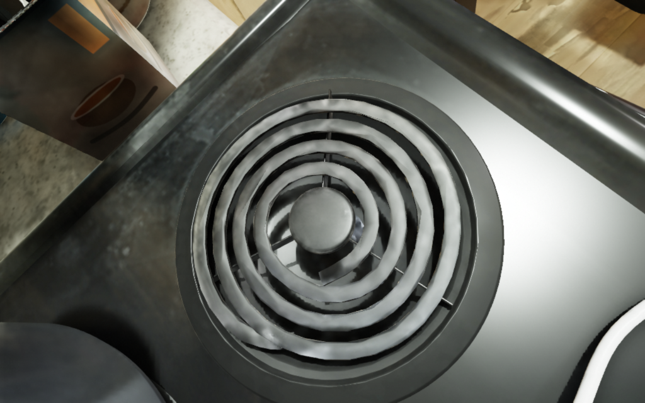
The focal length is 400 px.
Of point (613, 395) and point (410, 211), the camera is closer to point (613, 395).
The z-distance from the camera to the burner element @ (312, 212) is 22.0 cm.
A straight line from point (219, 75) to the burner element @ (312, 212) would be 12.3 cm long.
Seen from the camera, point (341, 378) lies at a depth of 20.4 cm.
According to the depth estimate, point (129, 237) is 25.8 cm from the camera.
